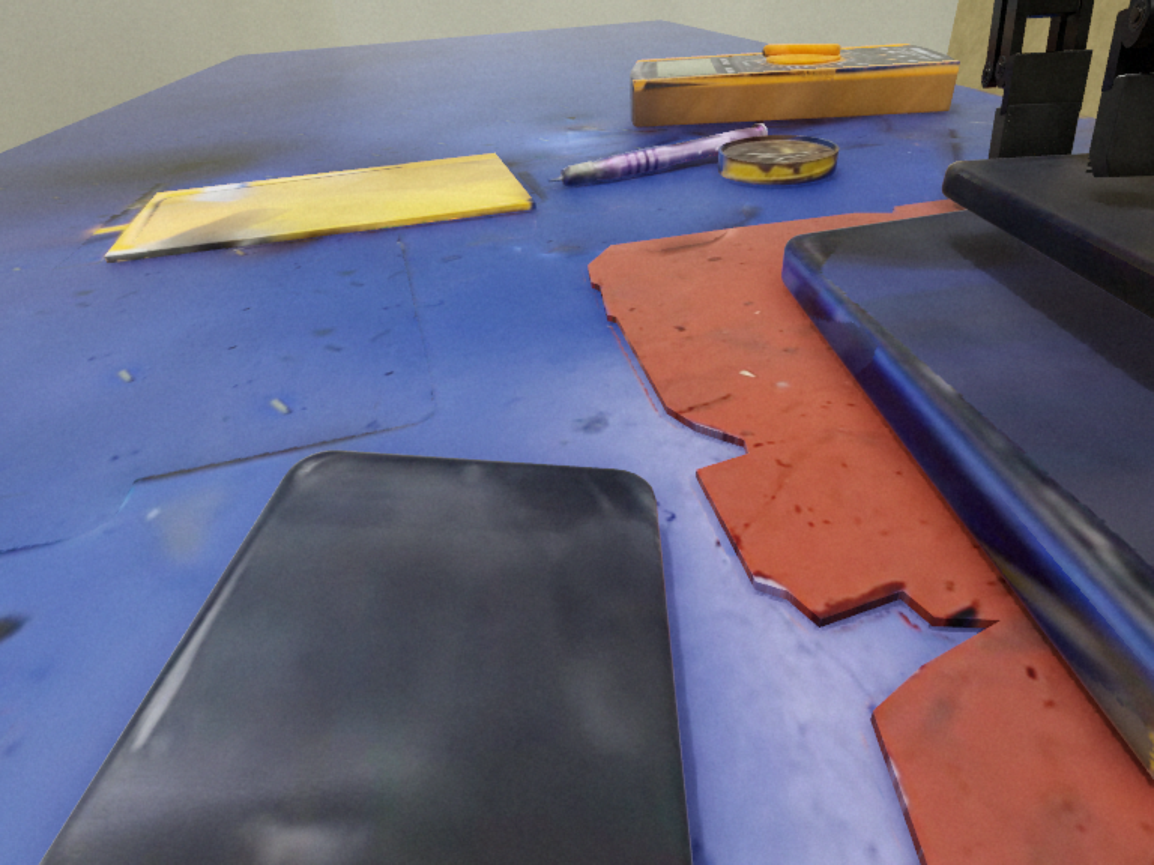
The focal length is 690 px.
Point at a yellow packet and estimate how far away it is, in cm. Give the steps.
Pixel: (248, 224)
Opposite edges: (128, 228), (516, 179)
Span in pixels = √((516 − 128)² + (228 − 179)²) = 391 px
Actual span ≈ 16.9 cm
Depth = focal length × actual span ÷ span in pixels = 690 × 16.9 ÷ 391 = 29.8 cm
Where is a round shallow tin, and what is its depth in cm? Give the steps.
Pixel: (785, 158)
Opposite edges: (718, 159), (836, 159)
Span in pixels = 836 − 718 = 118 px
Actual span ≈ 5.0 cm
Depth = focal length × actual span ÷ span in pixels = 690 × 5.0 ÷ 118 = 29.2 cm
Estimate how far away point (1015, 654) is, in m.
0.097
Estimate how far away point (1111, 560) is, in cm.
9.2
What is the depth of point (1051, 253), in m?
0.139
